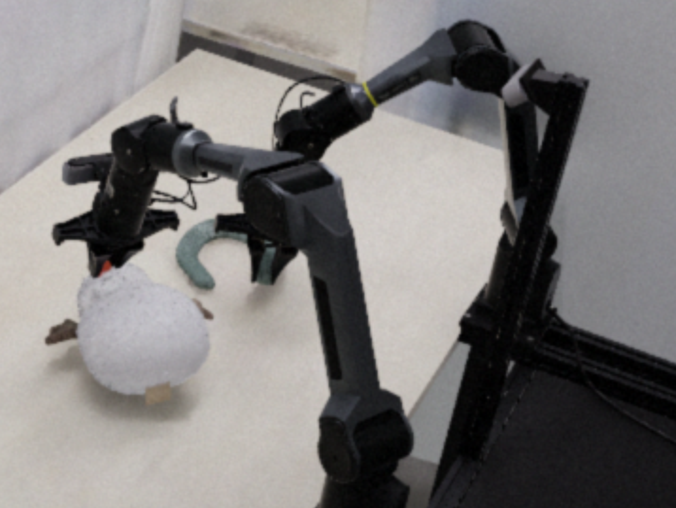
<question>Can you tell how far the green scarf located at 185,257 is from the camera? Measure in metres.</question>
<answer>2.48 meters</answer>
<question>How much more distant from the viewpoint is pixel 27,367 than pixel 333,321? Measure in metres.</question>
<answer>0.35 meters</answer>
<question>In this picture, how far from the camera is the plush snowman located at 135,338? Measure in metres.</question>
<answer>2.10 meters</answer>
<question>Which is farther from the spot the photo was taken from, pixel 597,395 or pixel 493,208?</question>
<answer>pixel 493,208</answer>
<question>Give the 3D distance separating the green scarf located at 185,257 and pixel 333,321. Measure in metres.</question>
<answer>0.65 meters</answer>
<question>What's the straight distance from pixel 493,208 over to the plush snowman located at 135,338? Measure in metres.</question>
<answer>0.91 meters</answer>
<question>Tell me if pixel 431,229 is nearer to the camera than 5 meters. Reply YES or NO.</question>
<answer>YES</answer>
